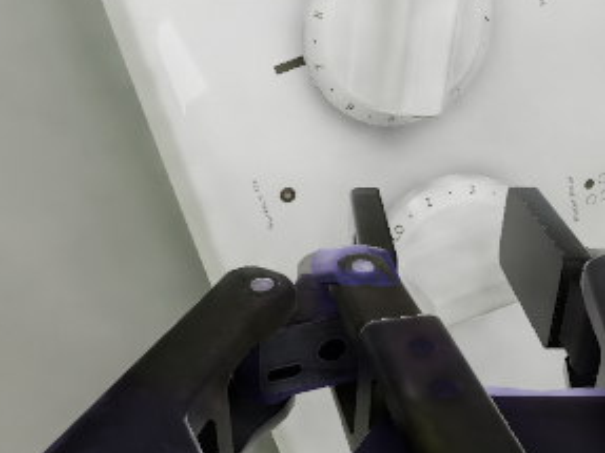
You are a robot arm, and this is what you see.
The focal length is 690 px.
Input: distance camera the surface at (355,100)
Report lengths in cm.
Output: 18.7cm
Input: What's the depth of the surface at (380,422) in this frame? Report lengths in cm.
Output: 9.6cm
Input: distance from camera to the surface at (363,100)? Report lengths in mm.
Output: 185mm
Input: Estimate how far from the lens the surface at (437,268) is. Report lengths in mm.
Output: 205mm
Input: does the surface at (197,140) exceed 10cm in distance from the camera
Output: Yes
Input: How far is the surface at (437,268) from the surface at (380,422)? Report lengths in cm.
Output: 11.5cm
